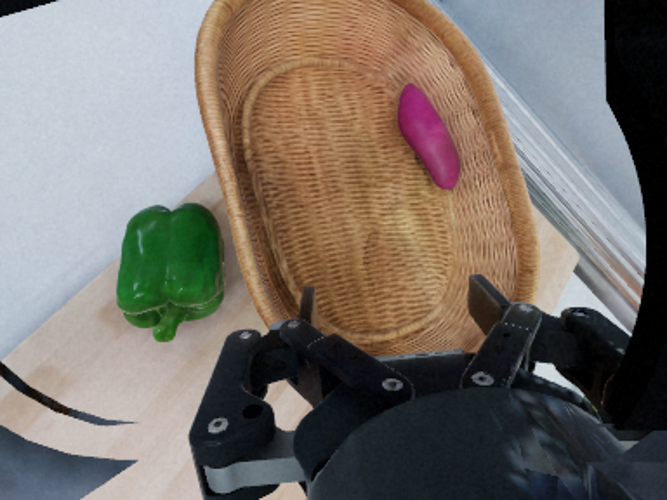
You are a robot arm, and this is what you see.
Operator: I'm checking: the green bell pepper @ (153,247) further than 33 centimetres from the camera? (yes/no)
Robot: no
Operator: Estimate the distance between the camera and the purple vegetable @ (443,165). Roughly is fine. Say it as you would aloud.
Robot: thirty-seven centimetres
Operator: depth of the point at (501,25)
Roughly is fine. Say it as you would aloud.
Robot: fifty-five centimetres
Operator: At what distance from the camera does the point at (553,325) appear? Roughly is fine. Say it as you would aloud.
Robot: fifteen centimetres
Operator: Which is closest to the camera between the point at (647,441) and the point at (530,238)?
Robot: the point at (647,441)
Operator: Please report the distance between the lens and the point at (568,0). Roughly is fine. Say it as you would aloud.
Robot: forty-eight centimetres
